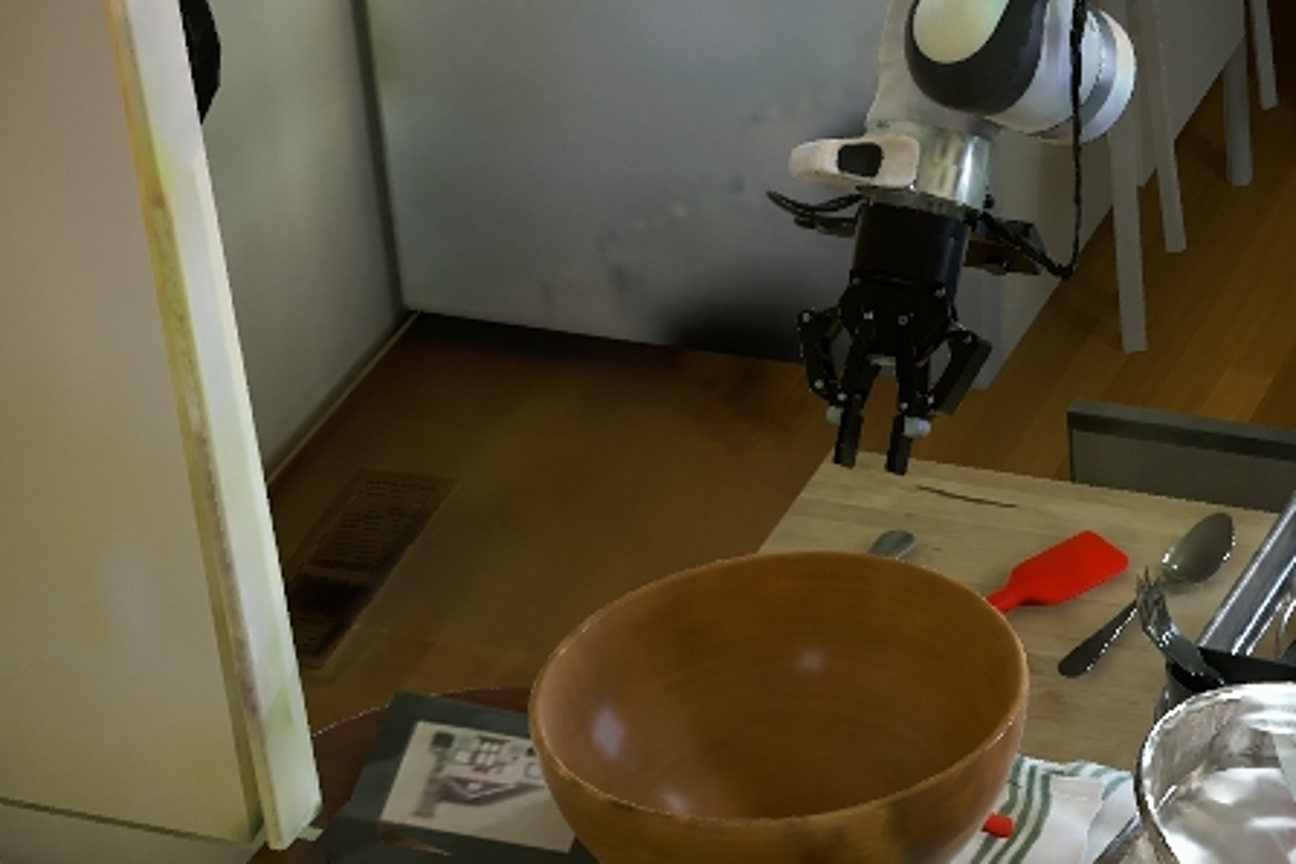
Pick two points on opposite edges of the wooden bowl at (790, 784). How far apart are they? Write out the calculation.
Physical span ≈ 28.0 cm
Edge pixels: (533, 740), (1019, 740)
Span in the image = 1019 − 533 = 486 px
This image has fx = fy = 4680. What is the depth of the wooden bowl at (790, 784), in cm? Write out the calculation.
Distance = focal length × physical span ÷ span in the image = 4680 × 28.0 ÷ 486 = 269.6 cm
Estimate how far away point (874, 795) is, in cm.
271.2
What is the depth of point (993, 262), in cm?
318.7
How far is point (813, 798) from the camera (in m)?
2.722
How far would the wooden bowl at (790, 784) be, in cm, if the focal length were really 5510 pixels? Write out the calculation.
Distance = focal length × physical span ÷ span in the image = 5510 × 28.0 ÷ 486 = 317.4 cm
